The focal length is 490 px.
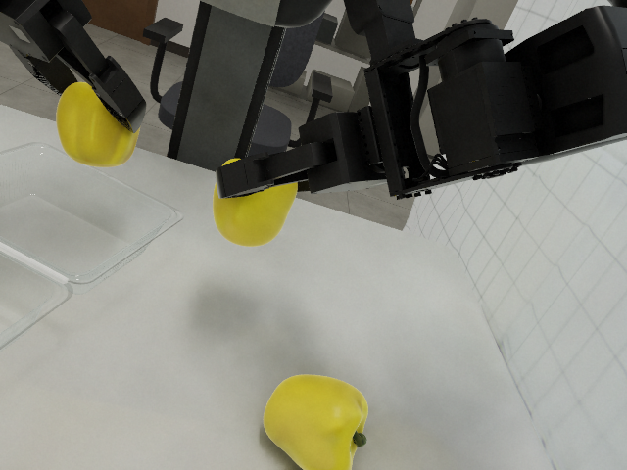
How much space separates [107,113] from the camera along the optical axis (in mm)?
486

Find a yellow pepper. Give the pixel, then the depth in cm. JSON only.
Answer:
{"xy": [310, 415], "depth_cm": 40.5}

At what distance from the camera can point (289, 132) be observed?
74.27 inches

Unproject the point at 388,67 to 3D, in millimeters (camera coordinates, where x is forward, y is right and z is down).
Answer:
(355, 54, -121)

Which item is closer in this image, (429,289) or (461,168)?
(461,168)

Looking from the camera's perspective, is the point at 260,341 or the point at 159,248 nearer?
the point at 260,341

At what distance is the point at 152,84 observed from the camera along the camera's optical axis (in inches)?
71.40

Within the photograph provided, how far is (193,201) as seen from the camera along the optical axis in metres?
0.73

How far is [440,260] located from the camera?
0.85 metres

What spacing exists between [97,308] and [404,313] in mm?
391

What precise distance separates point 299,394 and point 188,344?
0.14 metres

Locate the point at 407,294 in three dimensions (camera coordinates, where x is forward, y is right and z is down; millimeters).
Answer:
(725, 138, 87)

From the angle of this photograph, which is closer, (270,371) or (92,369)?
(92,369)

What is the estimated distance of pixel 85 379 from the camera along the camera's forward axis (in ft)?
1.41

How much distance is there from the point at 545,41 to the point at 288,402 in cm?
33.0

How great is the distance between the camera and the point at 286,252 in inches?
27.87

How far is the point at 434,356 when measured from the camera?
0.62 meters

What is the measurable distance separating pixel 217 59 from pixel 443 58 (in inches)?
24.29
